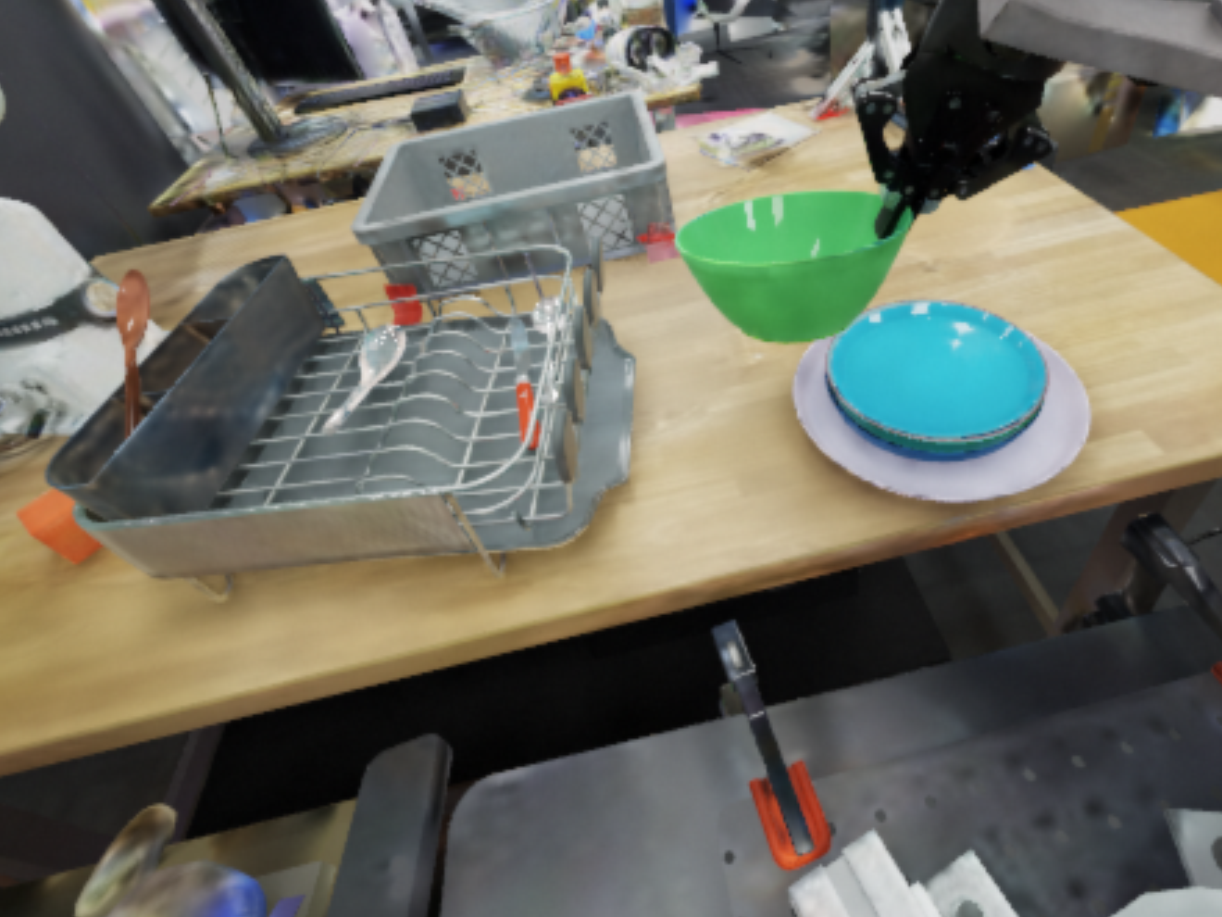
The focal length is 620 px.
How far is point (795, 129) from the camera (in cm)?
105.1
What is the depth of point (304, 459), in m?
0.565
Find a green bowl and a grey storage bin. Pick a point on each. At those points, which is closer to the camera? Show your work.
Green bowl: pixel (776, 240), depth ≈ 49.3 cm
Grey storage bin: pixel (629, 201), depth ≈ 79.3 cm
Depths: 49.3 < 79.3
Closer to the camera: green bowl
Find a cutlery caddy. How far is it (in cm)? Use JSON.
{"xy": [181, 454], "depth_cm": 50.1}
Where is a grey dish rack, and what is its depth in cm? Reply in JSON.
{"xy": [434, 473], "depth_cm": 55.8}
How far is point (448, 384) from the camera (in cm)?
64.8
